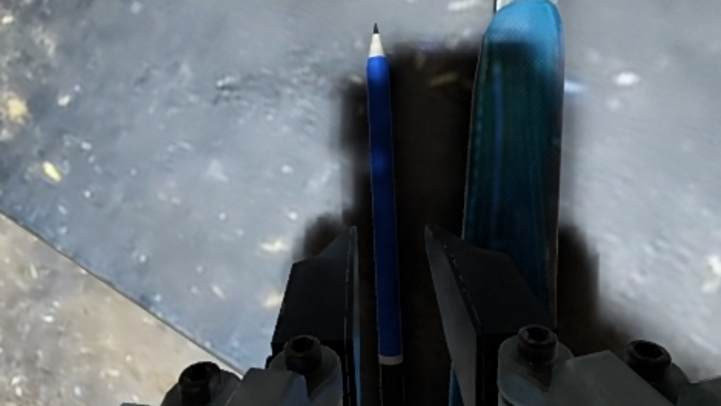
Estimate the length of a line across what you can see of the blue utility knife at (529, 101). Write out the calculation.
Actual size ~ 2.6 cm
Opposite edges: (471, 99), (564, 103)
Size in pixels = sqrt((564 - 471)**2 + (103 - 99)**2) = 93 px
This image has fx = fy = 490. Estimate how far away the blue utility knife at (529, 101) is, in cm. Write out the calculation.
Depth = focal length * actual size / size in pixels = 490 * 2.6 / 93 = 13.7 cm
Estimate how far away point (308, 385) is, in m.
0.06
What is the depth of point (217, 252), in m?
0.17
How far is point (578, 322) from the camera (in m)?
0.15
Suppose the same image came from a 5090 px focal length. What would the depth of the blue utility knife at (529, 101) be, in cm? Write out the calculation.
Depth = focal length * actual size / size in pixels = 5090 * 2.6 / 93 = 142.3 cm
